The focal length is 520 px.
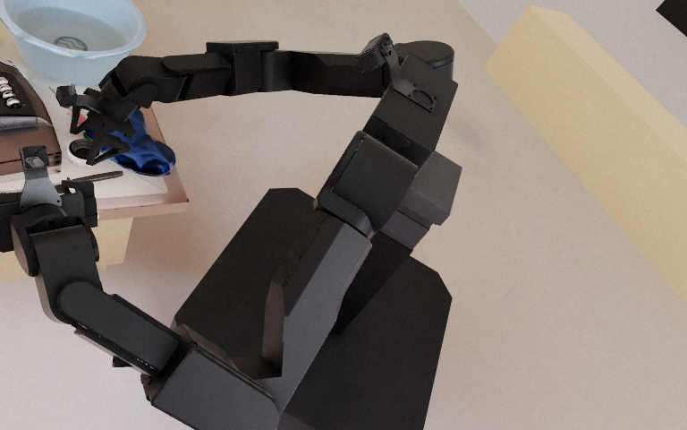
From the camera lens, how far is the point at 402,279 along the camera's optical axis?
1.448m

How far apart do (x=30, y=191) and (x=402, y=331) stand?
936 millimetres

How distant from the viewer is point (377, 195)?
28.49 inches

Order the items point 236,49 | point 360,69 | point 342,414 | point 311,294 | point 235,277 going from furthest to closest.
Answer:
1. point 235,277
2. point 342,414
3. point 236,49
4. point 360,69
5. point 311,294

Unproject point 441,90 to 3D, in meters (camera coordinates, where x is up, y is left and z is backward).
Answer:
(0.224, -0.177, -0.940)

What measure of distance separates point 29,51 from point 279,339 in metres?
0.782

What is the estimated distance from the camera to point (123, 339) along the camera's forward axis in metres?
0.608

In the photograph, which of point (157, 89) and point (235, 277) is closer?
point (157, 89)

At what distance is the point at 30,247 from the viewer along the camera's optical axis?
1.922 ft

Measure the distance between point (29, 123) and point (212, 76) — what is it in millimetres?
334

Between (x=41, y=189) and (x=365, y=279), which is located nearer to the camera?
(x=41, y=189)

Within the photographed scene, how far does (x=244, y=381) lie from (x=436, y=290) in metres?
0.908

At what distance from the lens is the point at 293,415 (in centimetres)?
107.1

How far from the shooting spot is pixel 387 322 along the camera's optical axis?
1.329 meters

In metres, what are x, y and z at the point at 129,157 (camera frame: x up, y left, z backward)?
(0.112, 0.415, -1.008)

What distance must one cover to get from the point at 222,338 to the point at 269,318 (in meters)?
0.406

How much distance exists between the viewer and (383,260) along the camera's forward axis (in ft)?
3.433

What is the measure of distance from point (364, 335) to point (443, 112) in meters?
0.617

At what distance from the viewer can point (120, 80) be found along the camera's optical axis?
92.2 centimetres

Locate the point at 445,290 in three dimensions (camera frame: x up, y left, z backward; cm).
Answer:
(-21.7, -29.4, -149.4)

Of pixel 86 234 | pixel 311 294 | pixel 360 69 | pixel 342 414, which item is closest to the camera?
pixel 86 234

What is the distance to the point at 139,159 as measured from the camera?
1.011m

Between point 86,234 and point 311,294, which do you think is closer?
point 86,234
